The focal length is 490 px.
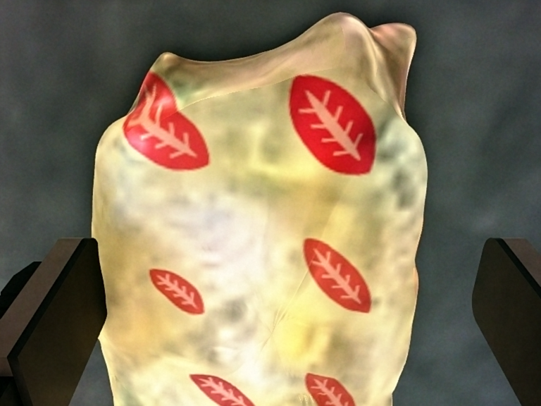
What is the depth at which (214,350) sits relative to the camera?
0.112 m

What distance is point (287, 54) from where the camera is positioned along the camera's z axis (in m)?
0.095

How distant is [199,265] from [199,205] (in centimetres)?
1.4

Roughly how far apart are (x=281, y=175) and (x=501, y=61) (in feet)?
0.206

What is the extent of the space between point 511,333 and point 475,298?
0.67 inches

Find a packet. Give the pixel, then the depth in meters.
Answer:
(224, 287), 0.107 meters

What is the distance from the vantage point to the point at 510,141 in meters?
0.126

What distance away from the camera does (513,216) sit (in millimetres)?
136

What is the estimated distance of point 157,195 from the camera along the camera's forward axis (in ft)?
0.318

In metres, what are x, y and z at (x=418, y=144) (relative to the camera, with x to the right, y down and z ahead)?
(0.029, -0.011, 0.097)

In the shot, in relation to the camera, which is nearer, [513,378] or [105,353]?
[513,378]

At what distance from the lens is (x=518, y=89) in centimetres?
11.9

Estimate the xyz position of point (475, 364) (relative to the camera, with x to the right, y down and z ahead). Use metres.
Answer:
(0.068, 0.054, 0.163)

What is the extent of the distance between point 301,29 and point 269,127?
32 millimetres

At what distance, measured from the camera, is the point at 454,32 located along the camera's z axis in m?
0.113

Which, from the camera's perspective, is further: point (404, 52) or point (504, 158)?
point (504, 158)

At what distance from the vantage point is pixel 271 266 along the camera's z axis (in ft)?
0.342
